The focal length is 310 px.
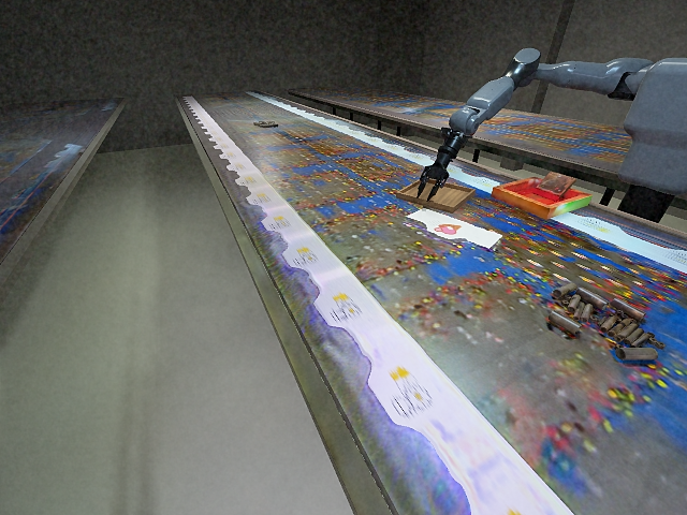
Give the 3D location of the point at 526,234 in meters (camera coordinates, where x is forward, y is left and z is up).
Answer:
(1.000, -0.594, 0.075)

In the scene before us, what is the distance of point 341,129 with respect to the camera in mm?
2419

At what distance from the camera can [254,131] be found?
2379 mm

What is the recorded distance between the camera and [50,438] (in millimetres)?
1426

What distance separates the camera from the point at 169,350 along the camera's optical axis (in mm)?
1846

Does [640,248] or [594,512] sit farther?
[640,248]

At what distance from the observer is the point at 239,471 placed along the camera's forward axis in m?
1.31

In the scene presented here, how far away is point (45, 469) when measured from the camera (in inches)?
51.91

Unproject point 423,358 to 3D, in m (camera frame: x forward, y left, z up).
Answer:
(0.595, -0.154, -0.196)

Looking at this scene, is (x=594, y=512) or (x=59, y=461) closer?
(x=594, y=512)

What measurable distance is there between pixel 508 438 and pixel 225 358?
1647 millimetres

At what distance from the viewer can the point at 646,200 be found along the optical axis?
1.09 meters

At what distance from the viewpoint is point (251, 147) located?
1967mm

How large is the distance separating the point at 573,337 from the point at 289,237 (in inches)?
30.58

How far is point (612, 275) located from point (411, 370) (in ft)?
2.14

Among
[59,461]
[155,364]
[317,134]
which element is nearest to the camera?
[59,461]

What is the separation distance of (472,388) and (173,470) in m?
1.40
